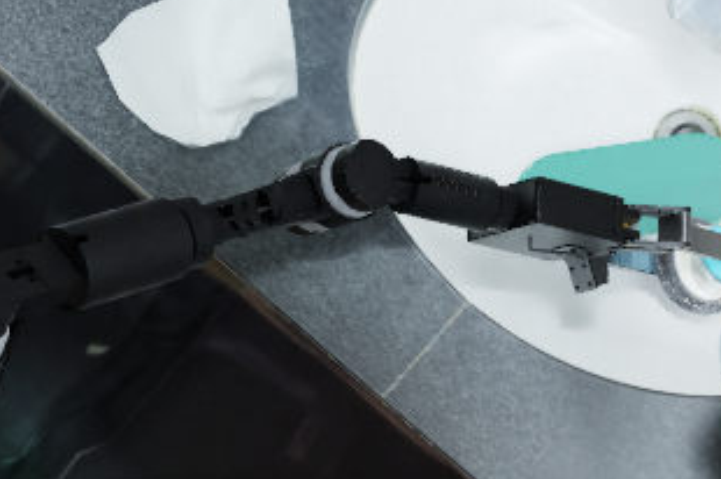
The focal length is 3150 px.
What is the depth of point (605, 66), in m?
2.87
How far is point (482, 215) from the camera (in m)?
2.58
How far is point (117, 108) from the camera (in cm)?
275.0
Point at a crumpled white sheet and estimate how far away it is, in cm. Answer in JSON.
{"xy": [184, 66], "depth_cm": 274.4}
